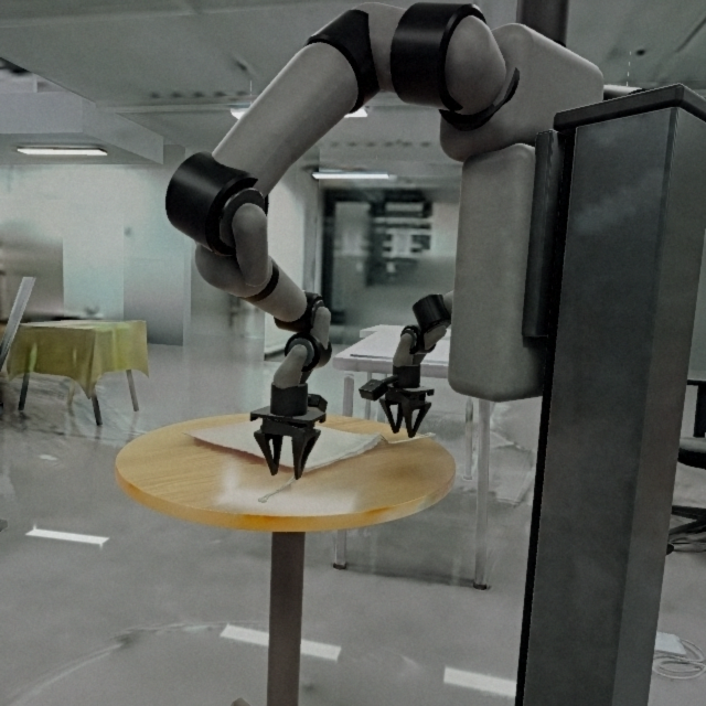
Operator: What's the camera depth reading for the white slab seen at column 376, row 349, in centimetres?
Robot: 216.5 cm.
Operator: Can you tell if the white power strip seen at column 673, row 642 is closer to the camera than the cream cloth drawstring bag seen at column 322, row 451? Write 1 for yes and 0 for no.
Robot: 0
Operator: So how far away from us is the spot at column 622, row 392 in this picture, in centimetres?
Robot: 54.0 cm.
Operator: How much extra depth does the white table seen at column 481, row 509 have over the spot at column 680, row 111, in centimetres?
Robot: 141.0 cm.
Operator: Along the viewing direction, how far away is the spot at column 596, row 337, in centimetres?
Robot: 55.9 cm.
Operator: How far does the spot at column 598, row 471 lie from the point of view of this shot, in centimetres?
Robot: 56.3 cm.
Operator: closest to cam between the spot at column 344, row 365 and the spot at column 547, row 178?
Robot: The spot at column 547, row 178.
